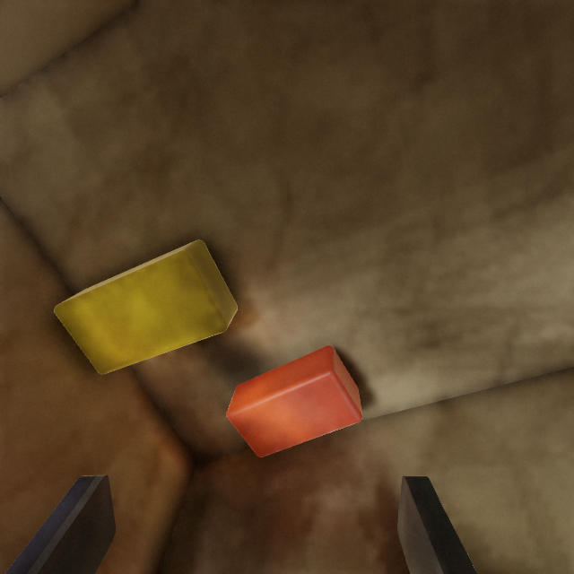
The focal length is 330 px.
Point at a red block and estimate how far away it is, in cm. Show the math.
Pixel: (316, 399)
Opposite edges: (237, 430), (352, 379)
Apparent span = √((352 − 237)² + (430 − 379)²) = 126 px
Actual span ≈ 5.6 cm
Distance from the camera = focal length × actual span / apparent span = 330 × 5.6 / 126 = 14.7 cm
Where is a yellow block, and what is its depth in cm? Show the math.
Pixel: (150, 323)
Opposite edges: (77, 344), (224, 279)
Apparent span = √((224 − 77)² + (344 − 279)²) = 161 px
Actual span ≈ 6.7 cm
Distance from the camera = focal length × actual span / apparent span = 330 × 6.7 / 161 = 13.7 cm
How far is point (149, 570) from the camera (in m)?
0.136
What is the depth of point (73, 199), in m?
0.138
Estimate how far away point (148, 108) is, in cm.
12.2
